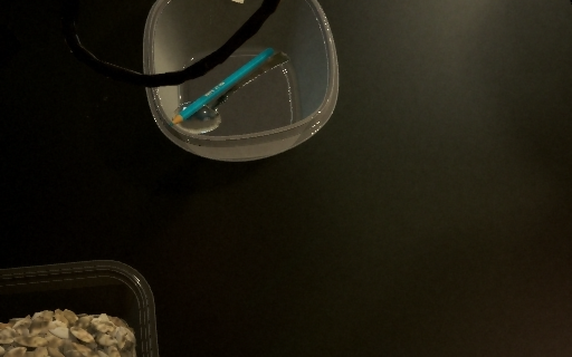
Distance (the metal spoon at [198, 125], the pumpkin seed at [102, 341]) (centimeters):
19.8
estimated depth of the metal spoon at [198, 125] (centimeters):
109.0
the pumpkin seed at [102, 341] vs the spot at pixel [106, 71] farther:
pumpkin seed at [102, 341]
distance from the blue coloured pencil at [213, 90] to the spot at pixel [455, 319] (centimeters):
28.0
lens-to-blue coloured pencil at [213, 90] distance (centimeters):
108.9
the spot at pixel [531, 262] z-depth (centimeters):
111.6
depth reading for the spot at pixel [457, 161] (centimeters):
114.9
